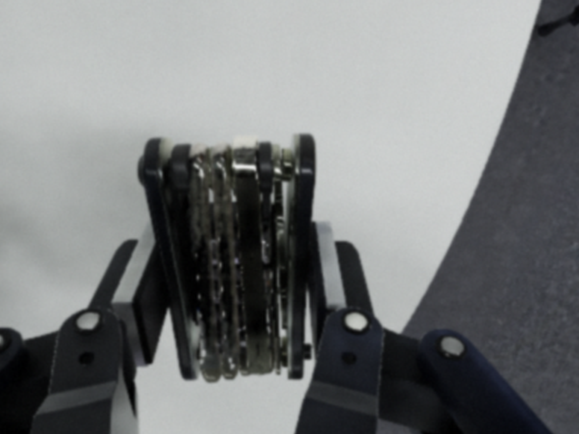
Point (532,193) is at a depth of 107.1 cm.
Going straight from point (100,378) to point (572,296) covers 143.5 cm.
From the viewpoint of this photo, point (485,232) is 113.4 cm away.
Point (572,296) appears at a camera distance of 126.0 cm.
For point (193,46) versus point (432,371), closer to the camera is point (432,371).
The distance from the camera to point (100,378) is 8.4 cm.
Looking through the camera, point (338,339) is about 9.3 cm away.
